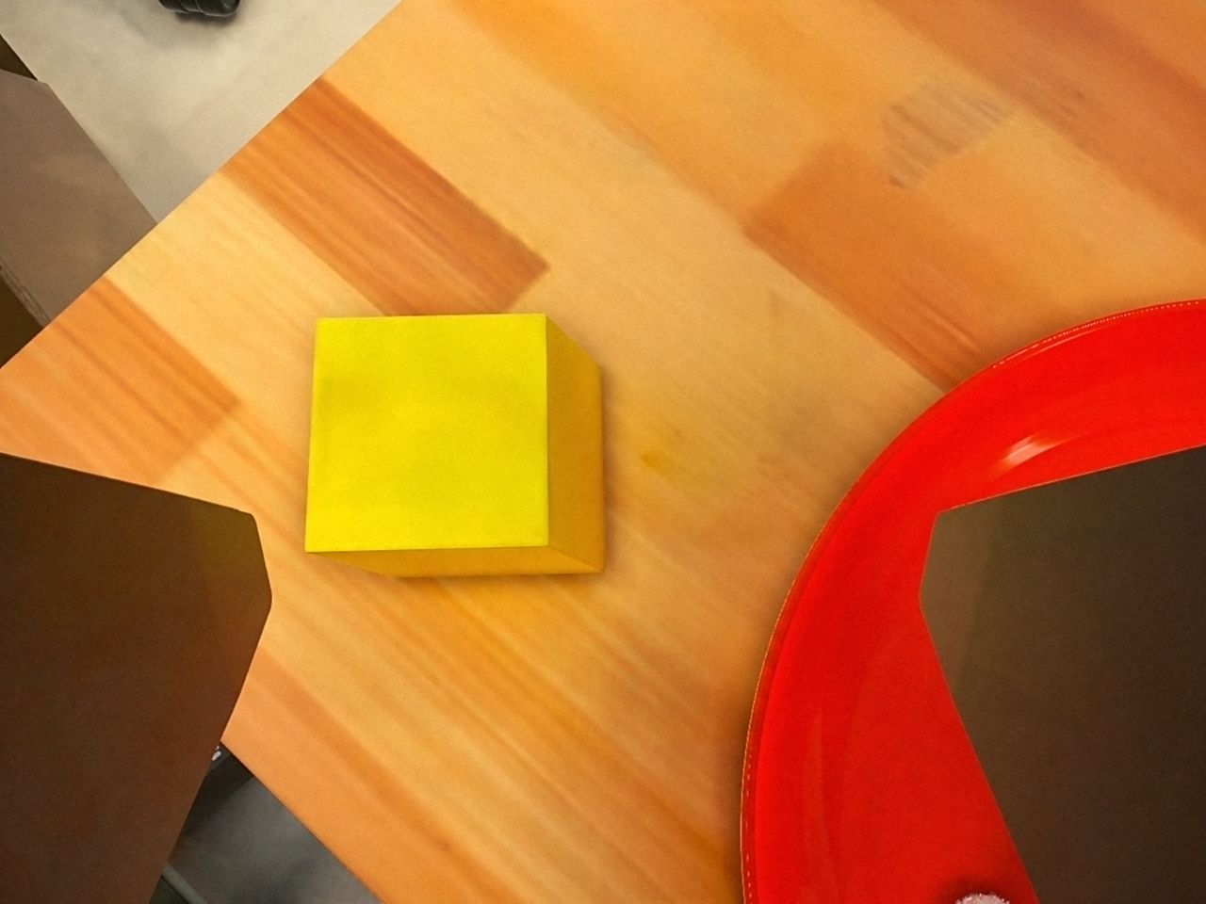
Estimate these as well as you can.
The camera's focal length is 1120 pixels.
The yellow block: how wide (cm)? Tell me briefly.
Something like 5.3 centimeters.
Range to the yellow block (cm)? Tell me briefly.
18.2 centimeters from the camera.
